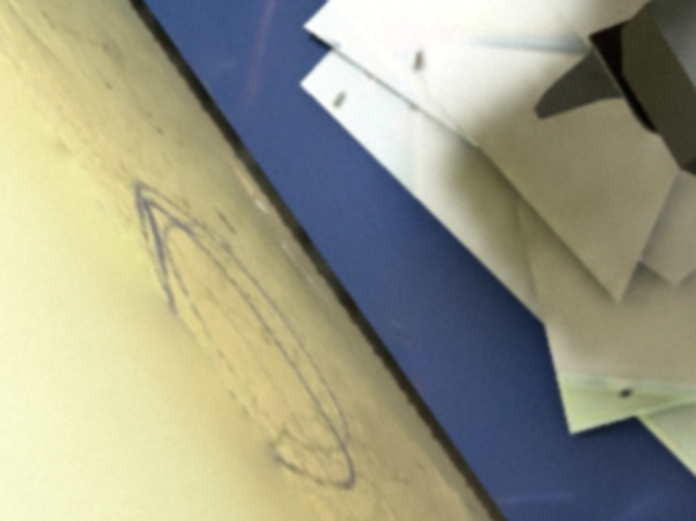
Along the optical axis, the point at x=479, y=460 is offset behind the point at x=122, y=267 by 5.7 inches.
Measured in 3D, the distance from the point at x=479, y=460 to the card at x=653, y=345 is 2.8 inches.
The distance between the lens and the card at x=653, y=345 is 17.6 inches.
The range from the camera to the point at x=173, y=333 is 12.6 inches.
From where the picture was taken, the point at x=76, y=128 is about 14.3 inches away.
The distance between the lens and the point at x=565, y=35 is 17.9 inches.
